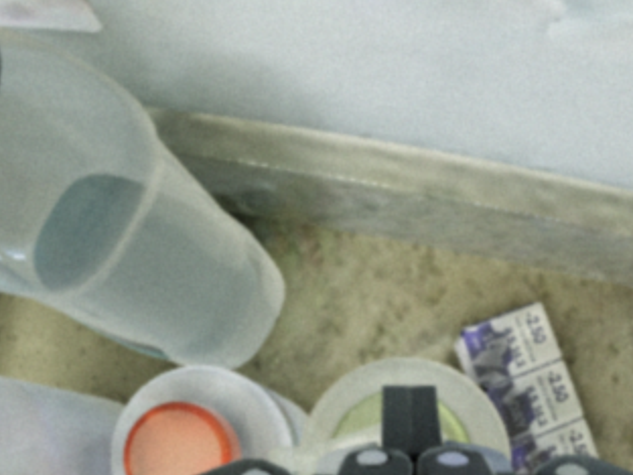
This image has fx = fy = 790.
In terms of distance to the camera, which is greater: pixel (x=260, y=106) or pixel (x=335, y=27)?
pixel (x=260, y=106)

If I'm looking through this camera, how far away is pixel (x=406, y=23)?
0.238 m

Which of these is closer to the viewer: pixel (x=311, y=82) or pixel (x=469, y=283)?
pixel (x=311, y=82)

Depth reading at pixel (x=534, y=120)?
0.280 m

